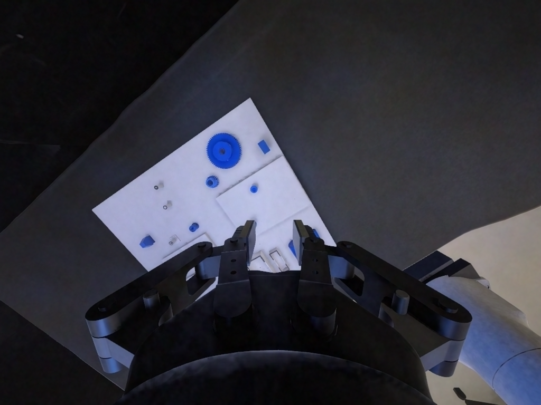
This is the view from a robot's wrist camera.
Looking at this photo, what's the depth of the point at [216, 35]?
29.0 cm

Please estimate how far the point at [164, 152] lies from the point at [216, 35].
21.5 cm

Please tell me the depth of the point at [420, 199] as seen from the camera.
35.9 cm

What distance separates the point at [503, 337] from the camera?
27.9 cm

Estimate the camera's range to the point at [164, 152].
33.8 cm

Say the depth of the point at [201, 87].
30.9 cm

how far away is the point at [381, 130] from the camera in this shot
32.6 cm

